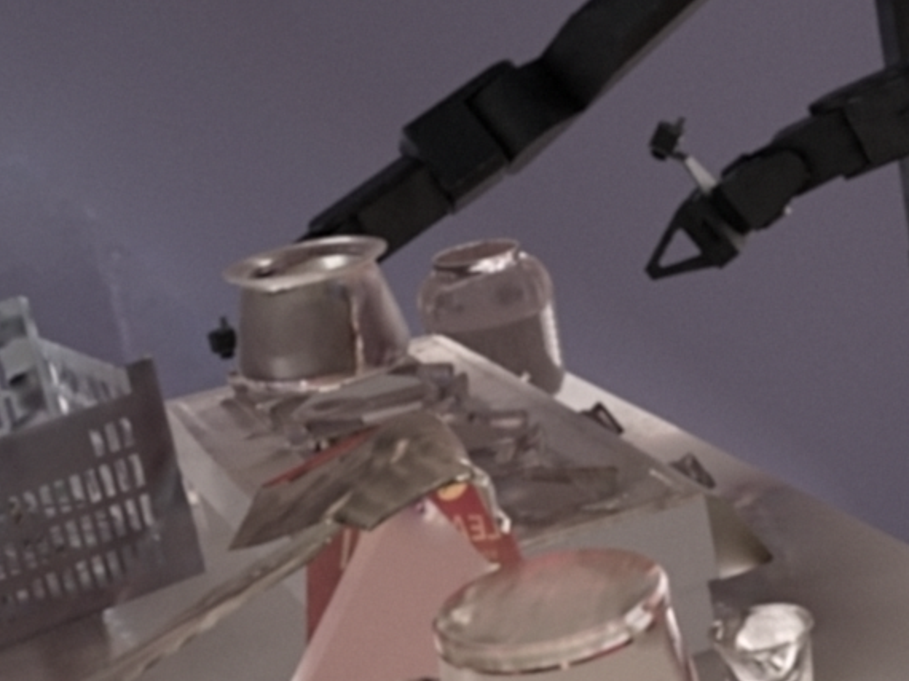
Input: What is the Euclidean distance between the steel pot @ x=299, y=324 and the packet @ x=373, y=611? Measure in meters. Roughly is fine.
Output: approx. 0.6 meters
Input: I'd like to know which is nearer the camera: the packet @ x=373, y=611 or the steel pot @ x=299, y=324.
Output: the packet
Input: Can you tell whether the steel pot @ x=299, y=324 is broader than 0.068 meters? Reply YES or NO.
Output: YES
